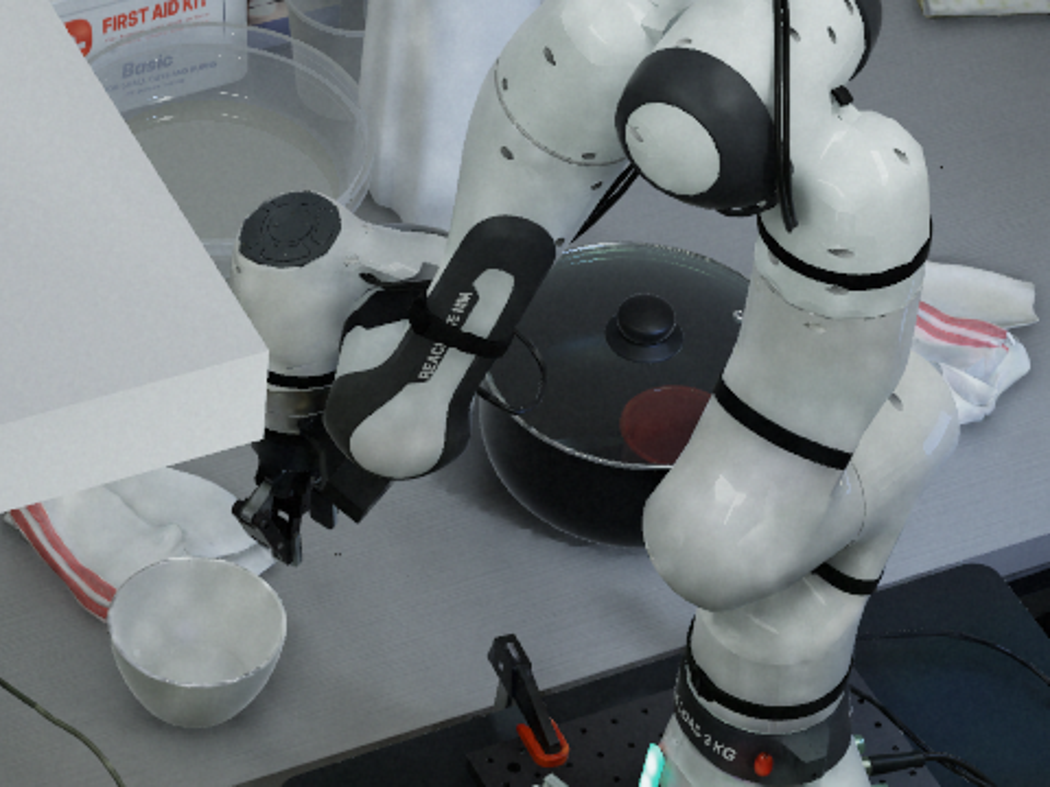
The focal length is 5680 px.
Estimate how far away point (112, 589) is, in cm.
423.8
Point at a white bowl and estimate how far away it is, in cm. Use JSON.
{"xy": [222, 635], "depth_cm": 421.6}
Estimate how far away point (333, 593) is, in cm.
428.1
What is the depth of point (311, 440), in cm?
397.2
